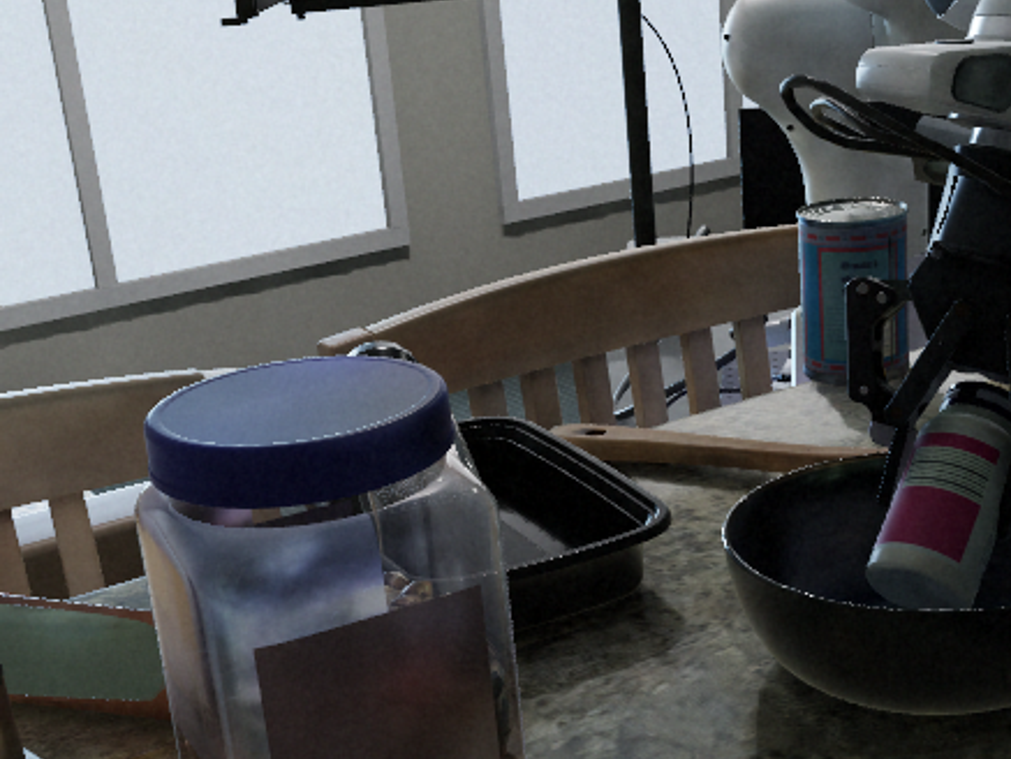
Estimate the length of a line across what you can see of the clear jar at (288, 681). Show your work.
Physical size ≈ 13.8 cm
Edge pixels: (166, 695), (515, 657)
Size in the image = √((515 - 166)² + (695 - 657)²) = 351 px
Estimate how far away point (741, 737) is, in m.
0.712
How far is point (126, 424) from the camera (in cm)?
102.8
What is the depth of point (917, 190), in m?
1.521
